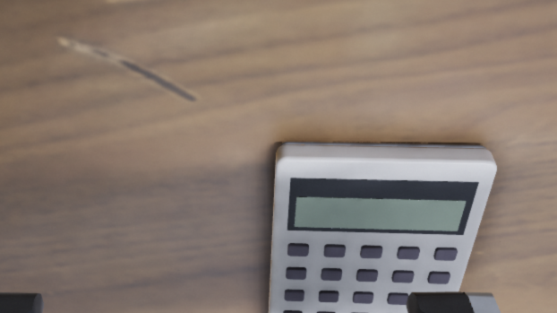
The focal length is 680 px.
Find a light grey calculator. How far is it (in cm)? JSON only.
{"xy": [397, 195], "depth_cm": 18.6}
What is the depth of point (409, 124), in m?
0.18
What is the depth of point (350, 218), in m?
0.19
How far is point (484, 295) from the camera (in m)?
0.13
